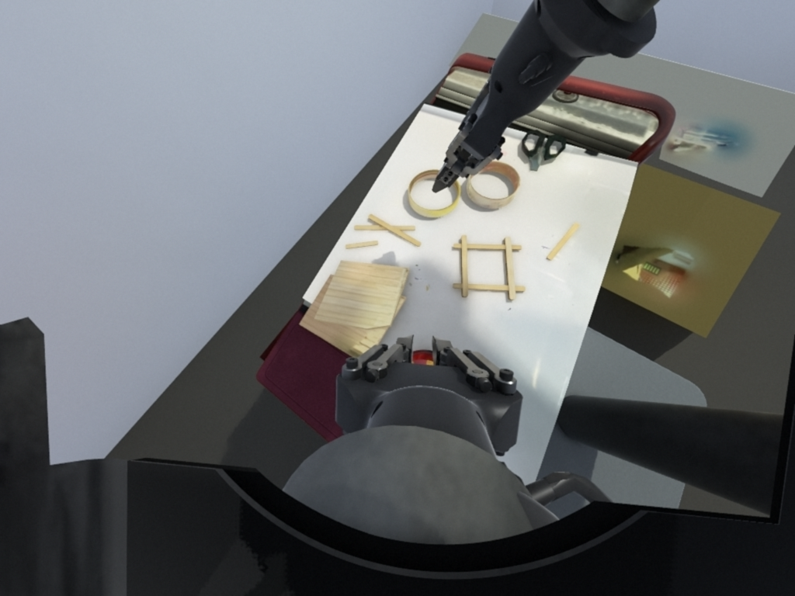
Operator: How wide do my fingers need to spread to hold the wooden panel seen at x=352, y=287? Roughly is fine.
Robot: 12 centimeters
Operator: What is the distance between the camera and the wooden panel seen at x=352, y=287? Roughly is fine.
Robot: 38 centimeters
